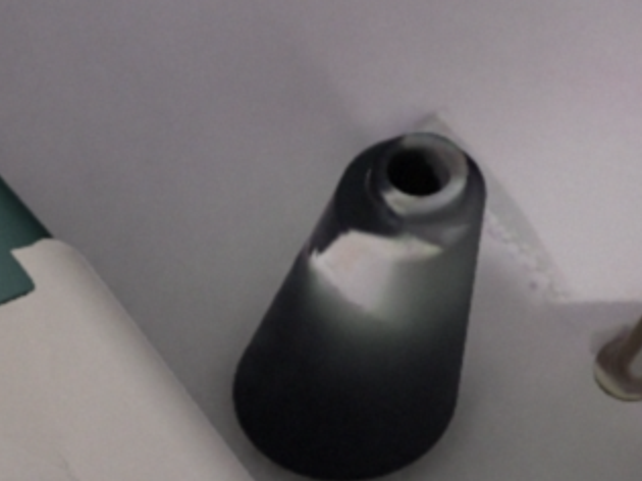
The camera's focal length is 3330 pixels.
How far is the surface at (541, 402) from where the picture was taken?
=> Relative to the camera, the surface at (541, 402) sits at a depth of 104.6 cm.
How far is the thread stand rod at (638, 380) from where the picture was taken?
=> Relative to the camera, the thread stand rod at (638, 380) sits at a depth of 104.5 cm.
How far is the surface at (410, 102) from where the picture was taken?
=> Relative to the camera, the surface at (410, 102) sits at a depth of 108.9 cm.
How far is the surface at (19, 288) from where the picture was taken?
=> Relative to the camera, the surface at (19, 288) sits at a depth of 80.1 cm.
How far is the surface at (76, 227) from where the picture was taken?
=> Relative to the camera, the surface at (76, 227) sits at a depth of 105.5 cm.
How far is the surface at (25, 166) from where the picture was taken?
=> Relative to the camera, the surface at (25, 166) sits at a depth of 106.3 cm.
